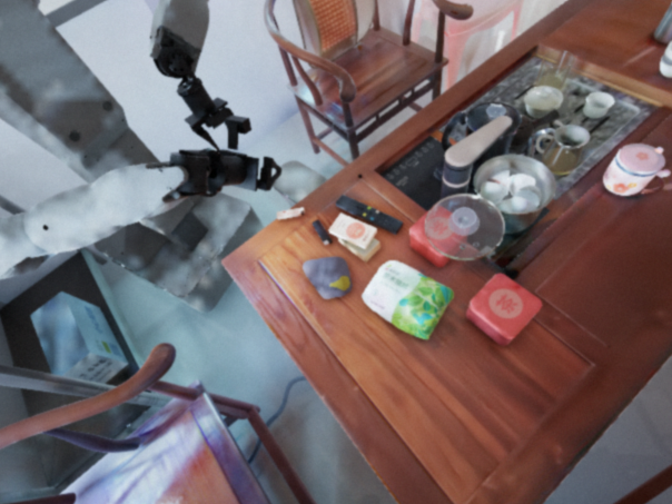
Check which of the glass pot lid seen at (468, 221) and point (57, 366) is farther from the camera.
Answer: point (57, 366)
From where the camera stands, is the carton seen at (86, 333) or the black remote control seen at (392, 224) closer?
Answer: the black remote control
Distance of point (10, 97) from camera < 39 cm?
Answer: no
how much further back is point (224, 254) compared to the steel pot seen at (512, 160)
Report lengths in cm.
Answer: ~71.8 cm
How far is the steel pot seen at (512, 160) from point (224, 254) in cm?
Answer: ~115.1 cm
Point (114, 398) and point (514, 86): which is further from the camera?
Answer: point (514, 86)
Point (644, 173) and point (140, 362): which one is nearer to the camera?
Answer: point (644, 173)
